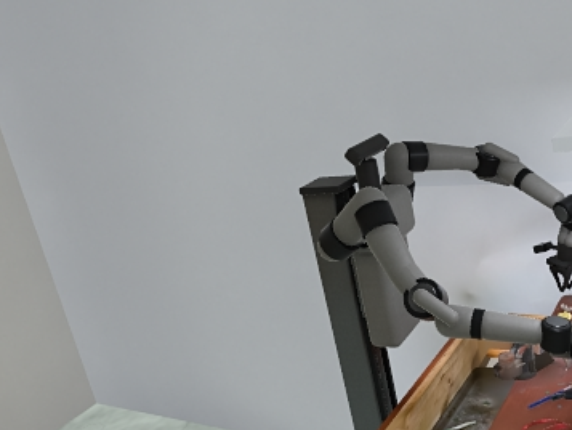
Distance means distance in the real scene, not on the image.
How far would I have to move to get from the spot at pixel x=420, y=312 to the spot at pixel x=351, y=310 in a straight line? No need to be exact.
About 0.5 m.

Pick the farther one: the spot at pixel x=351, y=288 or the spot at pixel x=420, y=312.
The spot at pixel x=351, y=288.

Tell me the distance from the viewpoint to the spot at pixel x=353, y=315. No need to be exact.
About 1.8 m.

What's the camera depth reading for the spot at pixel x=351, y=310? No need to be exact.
About 1.8 m.

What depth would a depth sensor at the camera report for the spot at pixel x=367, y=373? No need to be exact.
About 1.8 m.

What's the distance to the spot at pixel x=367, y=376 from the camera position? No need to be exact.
About 1.8 m.

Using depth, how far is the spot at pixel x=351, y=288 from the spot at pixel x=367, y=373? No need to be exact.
About 0.3 m.

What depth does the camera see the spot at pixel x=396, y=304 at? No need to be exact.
About 1.7 m.

